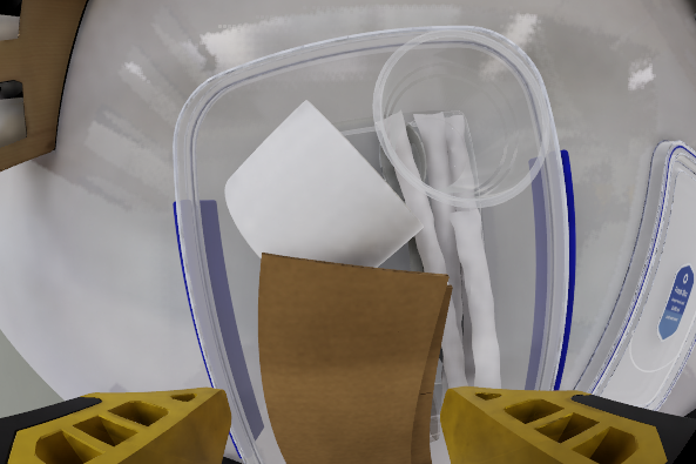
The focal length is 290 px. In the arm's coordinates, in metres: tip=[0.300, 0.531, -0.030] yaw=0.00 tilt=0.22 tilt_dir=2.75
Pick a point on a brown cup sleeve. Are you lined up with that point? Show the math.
Brown cup sleeve: at (339, 350)
Going straight down, the gripper lands at: (347, 374)
Offset right in the picture ≈ -0.003 m
Offset up in the picture ≈ 0.011 m
Picture right, in the arm's axes = (cos(yaw), sin(yaw)) = (cos(0.00), sin(0.00)) = (1.000, 0.000)
Picture up, in the arm's axes = (-sin(yaw), cos(yaw)) = (0.000, 1.000)
Move = offset right × picture right + offset up × picture up = -0.003 × (1.000, 0.000) + 0.011 × (0.000, 1.000) = (-0.003, 0.011) m
Goal = tip + move = (0.300, 0.531) + (-0.003, 0.011) = (0.297, 0.542) m
Length of the move = √((-0.003)² + 0.011²) = 0.011 m
Lined up (within 0.02 m)? 0.011 < 0.02, so yes
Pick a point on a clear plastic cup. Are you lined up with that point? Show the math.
Clear plastic cup: at (477, 108)
Going straight down, the gripper lands at: (347, 374)
Offset right in the picture ≈ 0.044 m
Offset up in the picture ≈ 0.092 m
Picture right, in the arm's axes = (cos(yaw), sin(yaw)) = (cos(0.00), sin(0.00)) = (1.000, 0.000)
Picture up, in the arm's axes = (-sin(yaw), cos(yaw)) = (0.000, 1.000)
Move = offset right × picture right + offset up × picture up = 0.044 × (1.000, 0.000) + 0.092 × (0.000, 1.000) = (0.044, 0.092) m
Goal = tip + move = (0.300, 0.531) + (0.044, 0.092) = (0.344, 0.623) m
Length of the move = √(0.044² + 0.092²) = 0.102 m
Lined up (within 0.02 m)? 0.102 ≥ 0.02, so no
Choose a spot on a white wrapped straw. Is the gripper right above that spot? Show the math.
White wrapped straw: at (479, 316)
Going straight down, the gripper lands at: (347, 374)
Offset right in the picture ≈ 0.048 m
Offset up in the picture ≈ 0.014 m
Picture right, in the arm's axes = (cos(yaw), sin(yaw)) = (cos(0.00), sin(0.00)) = (1.000, 0.000)
Picture up, in the arm's axes = (-sin(yaw), cos(yaw)) = (0.000, 1.000)
Move = offset right × picture right + offset up × picture up = 0.048 × (1.000, 0.000) + 0.014 × (0.000, 1.000) = (0.048, 0.014) m
Goal = tip + move = (0.300, 0.531) + (0.048, 0.014) = (0.348, 0.545) m
Length of the move = √(0.048² + 0.014²) = 0.050 m
Lined up (within 0.02 m)? 0.050 ≥ 0.02, so no
